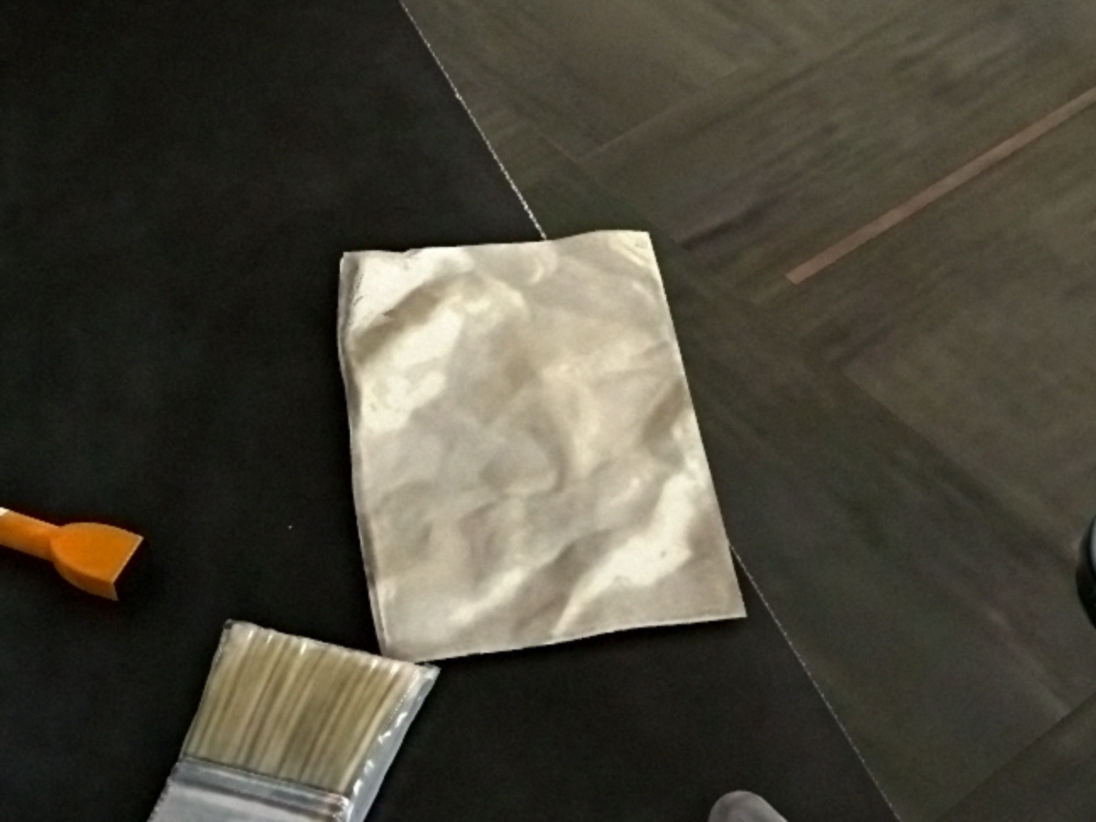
The breadth of the beige napkin is about 106 millimetres.
Looking at the beige napkin and the paint brush, the one further back is the beige napkin.
